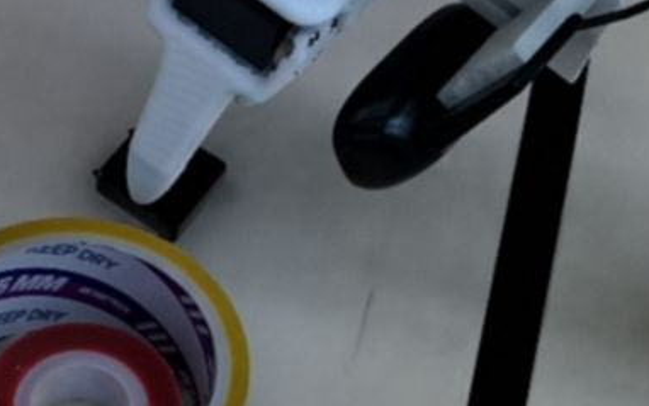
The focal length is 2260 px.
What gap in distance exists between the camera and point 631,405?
2.217 feet

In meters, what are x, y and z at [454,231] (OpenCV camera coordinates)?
(0.041, 0.009, 0.705)

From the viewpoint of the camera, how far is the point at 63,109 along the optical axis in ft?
2.336

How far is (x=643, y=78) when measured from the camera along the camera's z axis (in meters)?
0.752

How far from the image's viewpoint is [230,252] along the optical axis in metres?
0.689

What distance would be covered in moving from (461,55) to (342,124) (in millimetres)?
39

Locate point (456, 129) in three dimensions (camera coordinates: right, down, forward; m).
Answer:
(0.035, -0.019, 0.592)

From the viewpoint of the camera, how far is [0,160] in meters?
0.697

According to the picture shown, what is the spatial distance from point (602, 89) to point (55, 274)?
0.207 meters

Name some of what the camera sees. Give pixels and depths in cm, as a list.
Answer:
- large yellow tape roll (2, 287): 63.7 cm

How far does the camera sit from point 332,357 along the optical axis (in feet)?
2.203

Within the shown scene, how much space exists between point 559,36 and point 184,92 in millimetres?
100

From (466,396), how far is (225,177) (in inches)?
4.03

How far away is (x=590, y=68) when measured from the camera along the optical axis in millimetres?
752

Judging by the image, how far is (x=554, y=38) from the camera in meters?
0.578
